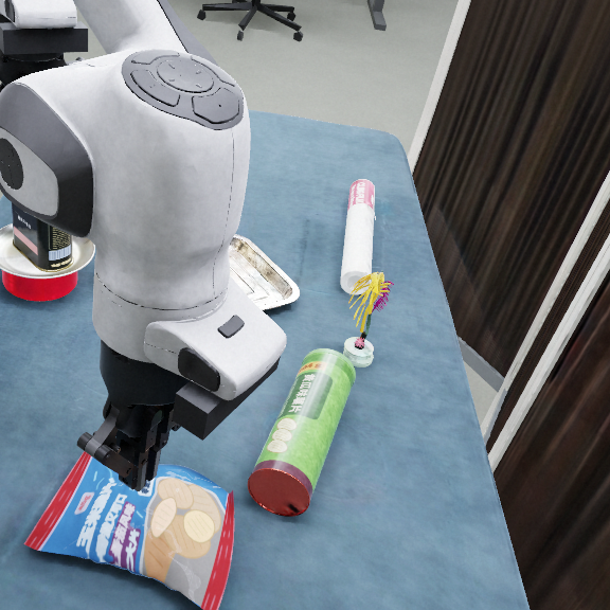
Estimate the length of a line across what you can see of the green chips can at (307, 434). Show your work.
Actual size ≈ 6.2 cm
Endpoints: (274, 423), (330, 443)
Size in pixels = √((330 - 274)² + (443 - 423)²) = 59 px
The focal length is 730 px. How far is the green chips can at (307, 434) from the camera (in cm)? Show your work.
Depth = focal length · actual size / size in pixels = 730 · 6.2 / 59 = 76.7 cm
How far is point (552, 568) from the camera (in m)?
1.22
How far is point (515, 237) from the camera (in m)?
1.67
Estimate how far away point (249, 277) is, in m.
1.08
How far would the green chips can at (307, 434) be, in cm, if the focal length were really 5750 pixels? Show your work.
Depth = focal length · actual size / size in pixels = 5750 · 6.2 / 59 = 604.2 cm
